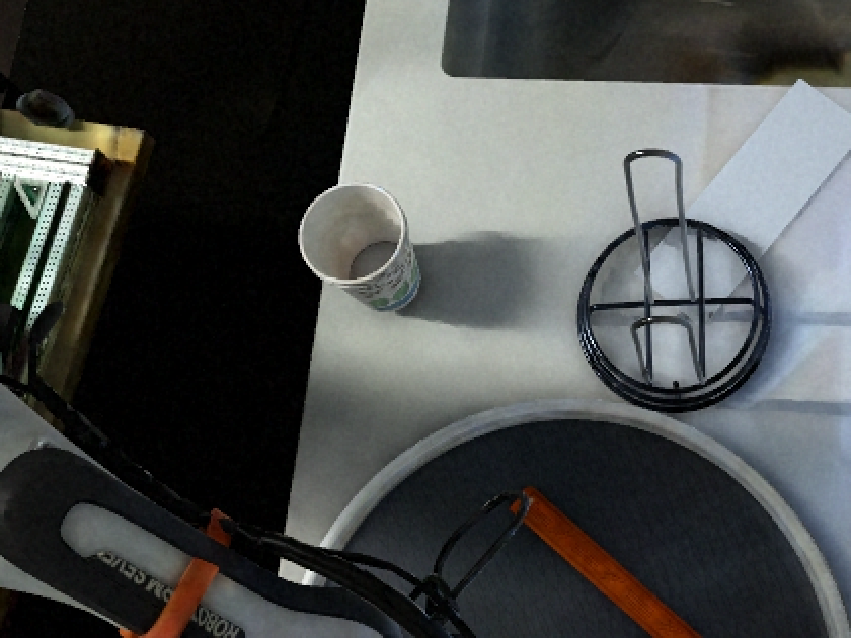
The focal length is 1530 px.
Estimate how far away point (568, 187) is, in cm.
136.4
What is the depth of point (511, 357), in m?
1.312
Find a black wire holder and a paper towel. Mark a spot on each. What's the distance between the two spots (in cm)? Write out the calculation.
Black wire holder: at (600, 369), depth ≈ 127.8 cm
Paper towel: at (783, 175), depth ≈ 133.7 cm
Offset in the image plane ≈ 23.0 cm
Depth offset = 133.7 − 127.8 = 5.9 cm
Distance = √(offset in the image plane² + depth offset²) = √(23.0² + 5.9²) = 23.7 cm
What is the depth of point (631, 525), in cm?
122.5
